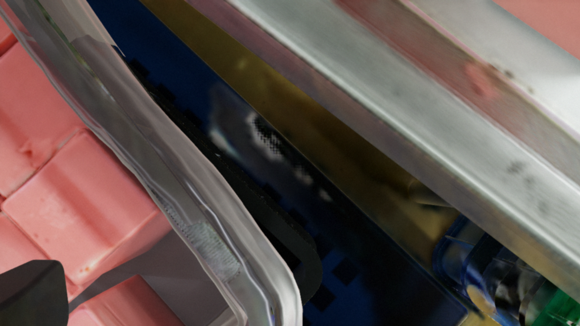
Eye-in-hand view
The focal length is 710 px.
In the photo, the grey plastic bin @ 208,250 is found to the left of the gripper.
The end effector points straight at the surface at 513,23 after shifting three inches to the right and zero inches up.
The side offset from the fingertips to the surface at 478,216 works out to three inches to the right.
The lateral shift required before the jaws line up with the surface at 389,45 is one inch to the right.
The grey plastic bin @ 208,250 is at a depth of twenty inches.
